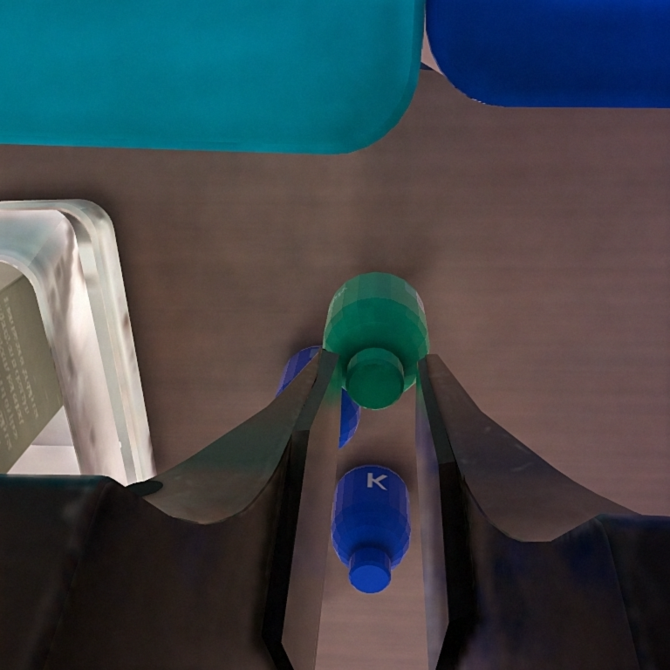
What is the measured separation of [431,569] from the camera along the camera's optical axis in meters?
0.105

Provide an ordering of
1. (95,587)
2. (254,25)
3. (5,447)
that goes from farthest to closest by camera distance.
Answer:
(5,447) > (254,25) > (95,587)

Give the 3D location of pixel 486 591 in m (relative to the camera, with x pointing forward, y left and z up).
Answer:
(0.065, -0.015, -0.026)

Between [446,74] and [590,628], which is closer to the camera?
[590,628]

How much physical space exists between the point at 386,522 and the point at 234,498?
0.462 feet

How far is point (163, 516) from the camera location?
0.136ft

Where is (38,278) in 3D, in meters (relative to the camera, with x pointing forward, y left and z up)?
(0.158, 0.073, 0.014)

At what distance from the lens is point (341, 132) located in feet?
0.219

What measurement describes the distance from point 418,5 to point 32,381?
0.521ft

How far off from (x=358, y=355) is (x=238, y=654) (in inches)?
3.31

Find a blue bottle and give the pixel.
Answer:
[372,490]

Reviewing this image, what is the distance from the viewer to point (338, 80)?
0.213ft

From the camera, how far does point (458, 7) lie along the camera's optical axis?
0.203ft

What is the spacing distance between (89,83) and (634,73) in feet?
0.181

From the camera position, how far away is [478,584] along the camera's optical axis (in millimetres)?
70

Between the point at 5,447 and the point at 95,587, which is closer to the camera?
the point at 95,587

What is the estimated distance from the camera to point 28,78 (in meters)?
0.067

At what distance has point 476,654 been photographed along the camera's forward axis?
2.92 inches
